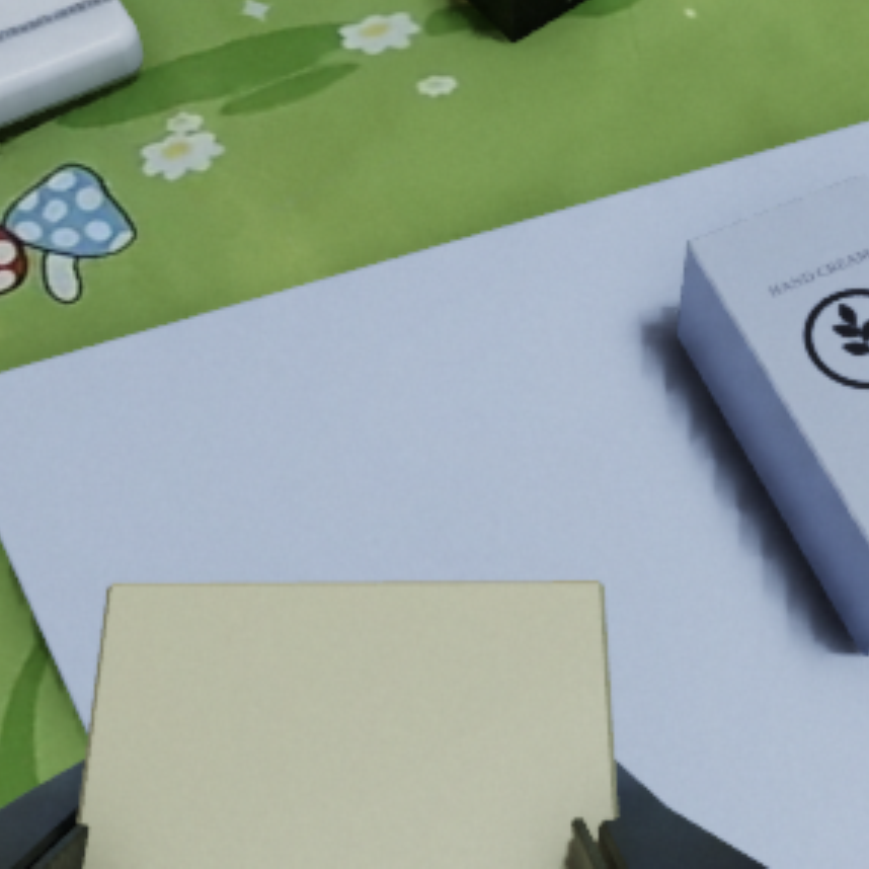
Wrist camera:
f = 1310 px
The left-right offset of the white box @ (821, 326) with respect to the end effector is 8 cm right.
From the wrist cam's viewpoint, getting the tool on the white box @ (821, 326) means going up.
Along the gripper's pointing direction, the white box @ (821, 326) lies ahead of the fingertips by 11 cm.
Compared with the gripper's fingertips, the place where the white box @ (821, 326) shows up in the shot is higher.
